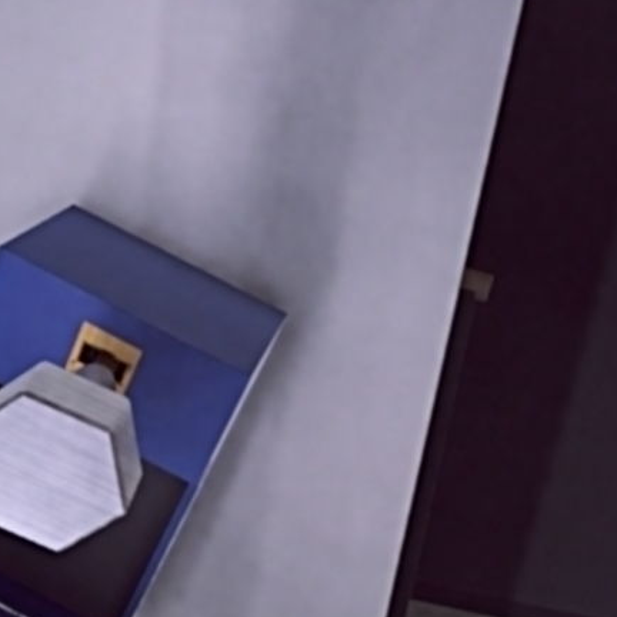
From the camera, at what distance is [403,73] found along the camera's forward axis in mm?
276

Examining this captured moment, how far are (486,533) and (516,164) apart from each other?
0.277m

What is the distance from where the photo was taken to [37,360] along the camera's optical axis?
264 millimetres

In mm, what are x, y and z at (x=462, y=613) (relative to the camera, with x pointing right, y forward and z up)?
(164, 1044, -326)

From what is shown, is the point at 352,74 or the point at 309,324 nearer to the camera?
the point at 352,74

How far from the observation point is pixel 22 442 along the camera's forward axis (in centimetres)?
20.6

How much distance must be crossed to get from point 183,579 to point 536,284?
396 mm

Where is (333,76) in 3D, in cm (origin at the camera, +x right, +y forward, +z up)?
(0.7, 27.9, 6.6)

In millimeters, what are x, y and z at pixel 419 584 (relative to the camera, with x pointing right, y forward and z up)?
(86, 758, -215)

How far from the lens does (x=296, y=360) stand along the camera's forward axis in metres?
0.309

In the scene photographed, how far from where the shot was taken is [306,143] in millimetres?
286

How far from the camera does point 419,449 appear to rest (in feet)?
1.023

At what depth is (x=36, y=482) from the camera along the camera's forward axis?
0.210 metres

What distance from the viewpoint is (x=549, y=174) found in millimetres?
643

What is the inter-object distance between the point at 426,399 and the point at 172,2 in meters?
0.141

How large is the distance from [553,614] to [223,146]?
1.895 feet

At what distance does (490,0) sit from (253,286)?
107mm

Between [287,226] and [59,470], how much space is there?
11.6 centimetres

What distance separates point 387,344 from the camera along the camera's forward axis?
0.302 metres
